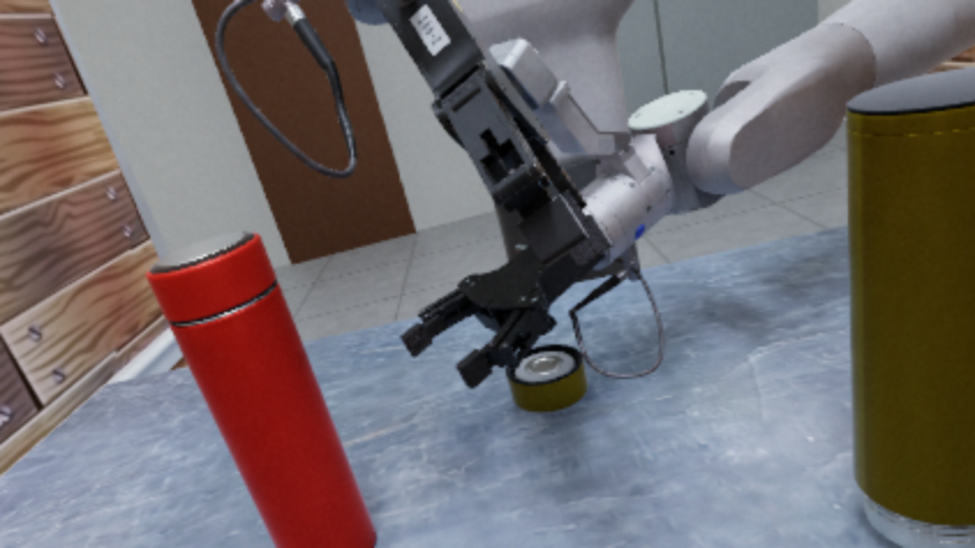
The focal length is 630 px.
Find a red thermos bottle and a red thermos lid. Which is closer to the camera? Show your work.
Red thermos bottle: pixel (322, 542), depth ≈ 39.5 cm
Red thermos lid: pixel (188, 276), depth ≈ 32.5 cm
Comparison: 32.5 < 39.5
Closer: red thermos lid
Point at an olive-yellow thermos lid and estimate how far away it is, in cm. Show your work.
Pixel: (555, 389)
Opposite edges: (508, 386), (586, 370)
Size in the image = √((586 − 508)² + (386 − 370)²) = 80 px
Physical size ≈ 6.4 cm
Distance = focal length × physical size ÷ size in the image = 630 × 6.4 ÷ 80 = 50.4 cm
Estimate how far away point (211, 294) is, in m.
0.330
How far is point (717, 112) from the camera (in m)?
0.458
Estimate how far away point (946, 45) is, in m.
0.519
